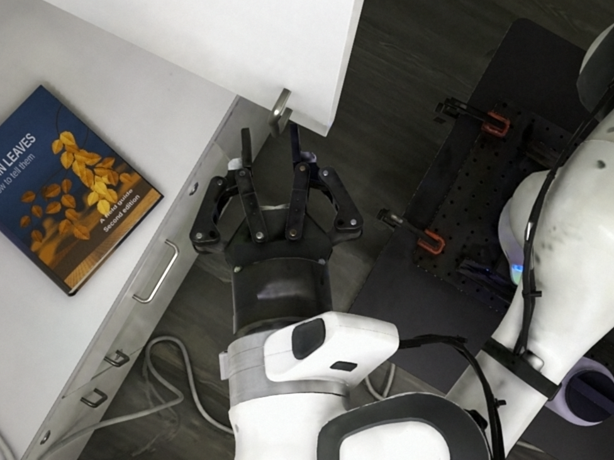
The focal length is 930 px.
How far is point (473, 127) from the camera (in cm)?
149.2
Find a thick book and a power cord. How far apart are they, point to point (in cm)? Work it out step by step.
Thick book: pixel (37, 183), depth ≈ 132.6 cm
Power cord: pixel (219, 426), depth ≈ 216.5 cm
Offset in the image plane ≈ 62.0 cm
Depth offset = 216.5 - 132.6 = 83.9 cm
Straight-line distance = sqrt(offset in the image plane^2 + depth offset^2) = sqrt(62.0^2 + 83.9^2) = 104.3 cm
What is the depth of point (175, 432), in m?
2.185
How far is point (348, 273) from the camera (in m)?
2.216
